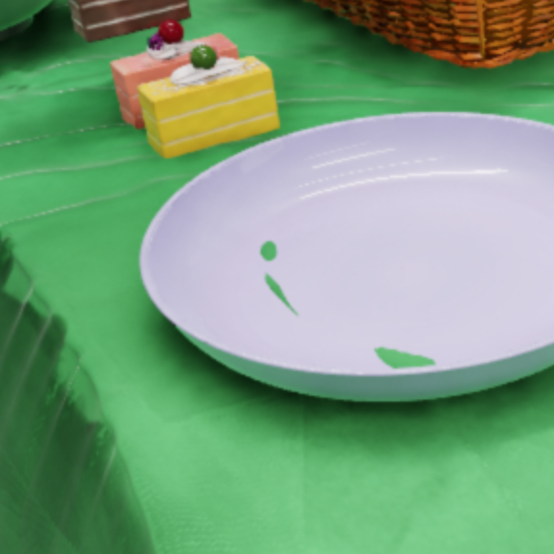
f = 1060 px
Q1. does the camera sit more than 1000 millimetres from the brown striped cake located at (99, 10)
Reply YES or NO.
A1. NO

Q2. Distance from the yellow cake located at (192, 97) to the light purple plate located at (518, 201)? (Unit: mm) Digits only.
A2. 174

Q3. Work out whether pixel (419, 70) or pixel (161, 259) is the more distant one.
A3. pixel (419, 70)

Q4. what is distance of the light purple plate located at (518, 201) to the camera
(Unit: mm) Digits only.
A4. 450

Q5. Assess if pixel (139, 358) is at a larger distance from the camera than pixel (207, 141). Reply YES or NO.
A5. NO

